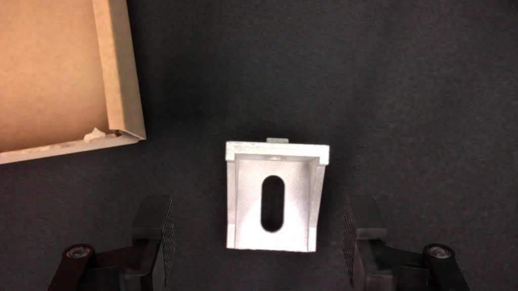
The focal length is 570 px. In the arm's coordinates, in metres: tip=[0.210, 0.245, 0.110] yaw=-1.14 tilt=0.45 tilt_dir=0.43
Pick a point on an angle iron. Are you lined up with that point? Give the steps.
Angle iron: pixel (261, 161)
Where the gripper would land: (258, 216)
Error right in the image: about 0.002 m
Error up in the image: about 0.022 m
Image right, in the arm's axes = (cos(yaw), sin(yaw)) = (cos(-1.14), sin(-1.14)) = (0.418, -0.909)
Image up, in the arm's axes = (-sin(yaw), cos(yaw)) = (0.909, 0.418)
Move = error right * image right + error up * image up = 0.002 * (0.418, -0.909) + 0.022 * (0.909, 0.418) = (0.021, 0.007) m
New position = tip + move = (0.210, 0.245) + (0.021, 0.007) = (0.231, 0.252) m
Length of the move = sqrt(0.021^2 + 0.007^2) = 0.022 m
Lined up (within 0.02 m)? 0.022 >= 0.02, so no
